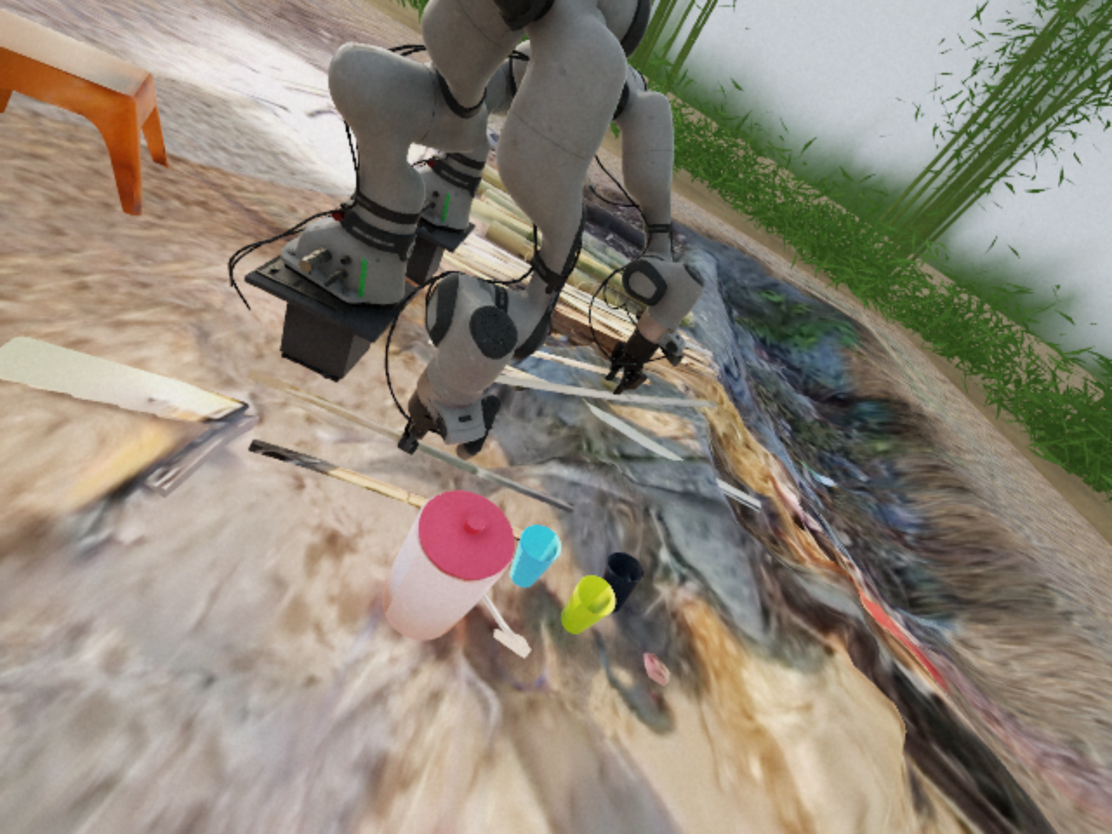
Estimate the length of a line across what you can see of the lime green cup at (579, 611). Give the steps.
Real span ≈ 10.8 cm
Opposite edges: (564, 627), (608, 584)
Span in the image = √((608 - 564)² + (627 - 584)²) = 62 px
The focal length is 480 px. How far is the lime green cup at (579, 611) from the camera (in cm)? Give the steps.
Distance = focal length × real span / span in the image = 480 × 10.8 / 62 = 83.6 cm
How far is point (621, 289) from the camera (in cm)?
201.1
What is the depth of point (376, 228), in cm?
82.3
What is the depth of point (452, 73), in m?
0.649
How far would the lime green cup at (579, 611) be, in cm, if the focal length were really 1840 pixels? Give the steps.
Distance = focal length × real span / span in the image = 1840 × 10.8 / 62 = 320.5 cm
